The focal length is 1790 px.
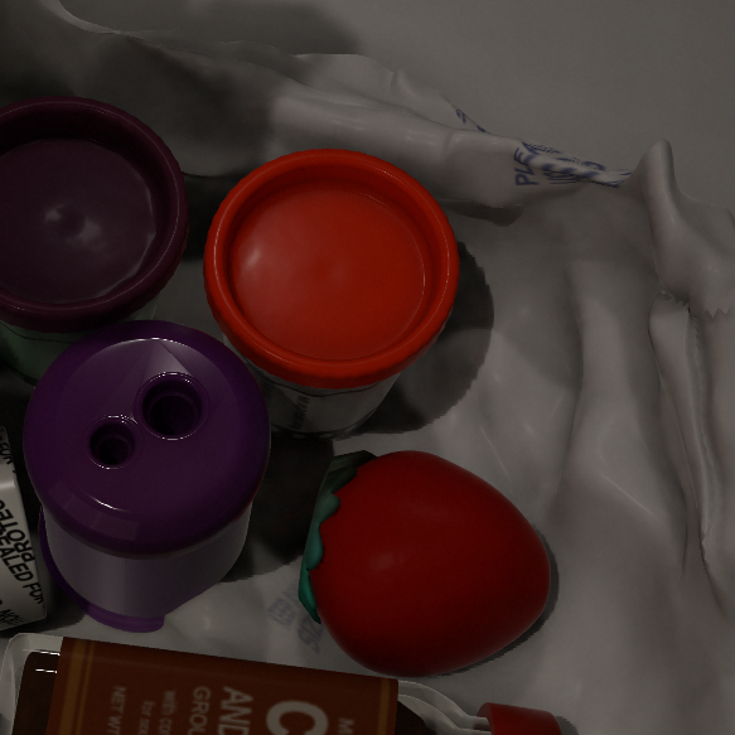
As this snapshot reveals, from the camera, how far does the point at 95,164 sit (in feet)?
1.197

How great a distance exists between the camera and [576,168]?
1.196 feet

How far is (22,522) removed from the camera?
0.341 m

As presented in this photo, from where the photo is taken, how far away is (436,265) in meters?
0.361

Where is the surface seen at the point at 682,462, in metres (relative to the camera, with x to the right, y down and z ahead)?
(0.062, 0.019, 0.354)

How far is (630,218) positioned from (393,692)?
10.8 cm

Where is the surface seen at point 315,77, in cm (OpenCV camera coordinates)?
(-1.2, -6.6, 40.7)

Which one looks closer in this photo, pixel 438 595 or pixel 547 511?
pixel 438 595

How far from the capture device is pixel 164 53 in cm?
39.0

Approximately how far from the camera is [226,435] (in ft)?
1.076

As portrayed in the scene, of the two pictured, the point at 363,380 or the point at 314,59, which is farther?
the point at 314,59

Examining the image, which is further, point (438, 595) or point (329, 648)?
point (329, 648)

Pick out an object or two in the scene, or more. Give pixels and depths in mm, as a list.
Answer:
- red strawberry toy (396, 544): 348 mm

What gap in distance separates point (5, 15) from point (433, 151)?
0.096 m

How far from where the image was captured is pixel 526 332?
15.83 inches

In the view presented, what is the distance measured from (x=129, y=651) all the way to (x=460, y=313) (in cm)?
11.7

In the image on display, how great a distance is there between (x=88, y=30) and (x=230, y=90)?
1.33 inches

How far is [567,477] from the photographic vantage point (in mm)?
371
